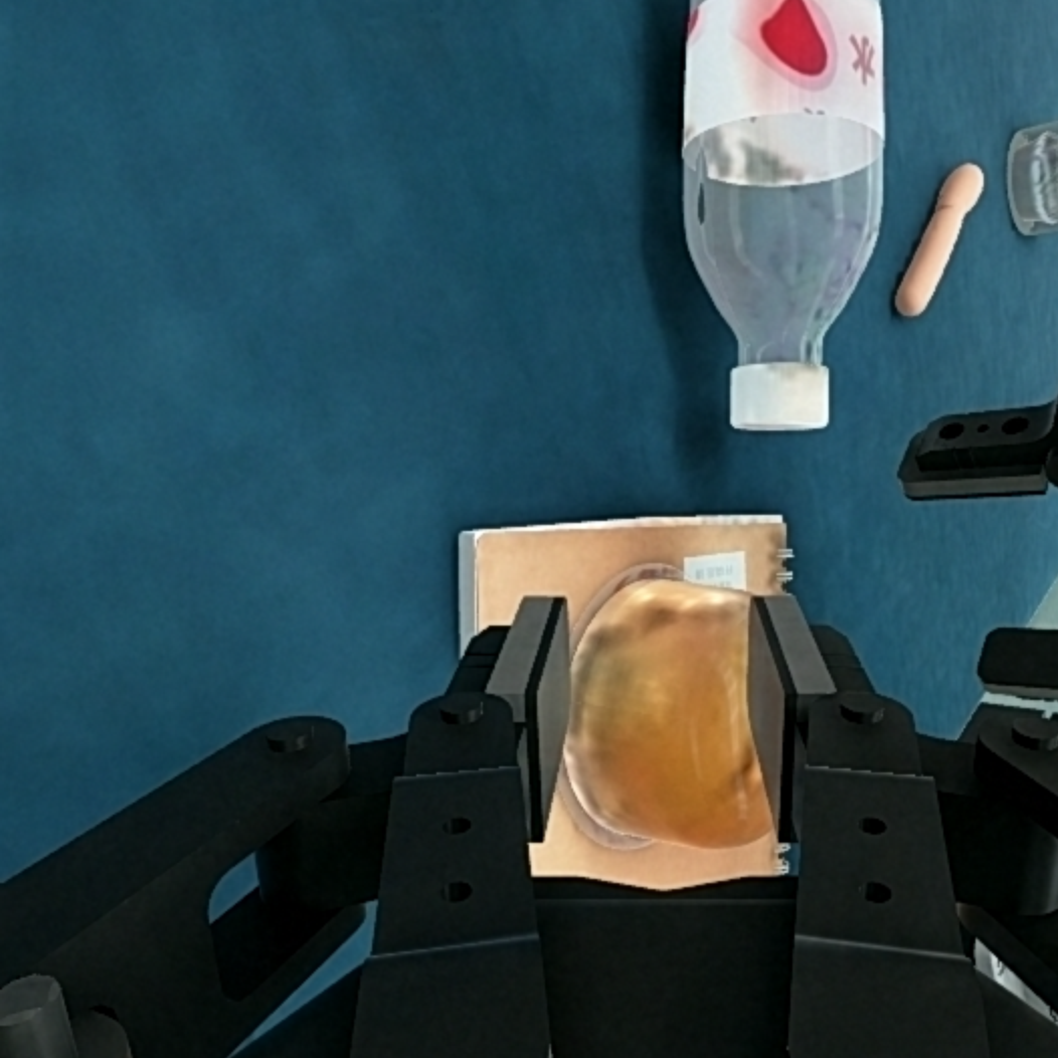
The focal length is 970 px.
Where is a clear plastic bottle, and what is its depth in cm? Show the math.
Location: (797, 17)
Edge pixels: (683, 138), (883, 138)
Size in pixels = 883 − 683 = 200 px
Physical size ≈ 5.9 cm
Depth = focal length × physical size ÷ size in pixels = 970 × 5.9 ÷ 200 = 28.6 cm
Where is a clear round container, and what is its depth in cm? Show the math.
Location: (1038, 198)
Edge pixels: (1034, 126), (1040, 233)
Size in pixels = √((1040 − 1034)² + (233 − 126)²) = 107 px
Physical size ≈ 5.8 cm
Depth = focal length × physical size ÷ size in pixels = 970 × 5.8 ÷ 107 = 52.6 cm
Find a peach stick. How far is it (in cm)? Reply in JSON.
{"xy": [960, 184], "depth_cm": 46.9}
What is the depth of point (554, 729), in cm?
14.0
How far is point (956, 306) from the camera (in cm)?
50.2
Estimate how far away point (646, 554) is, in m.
0.296
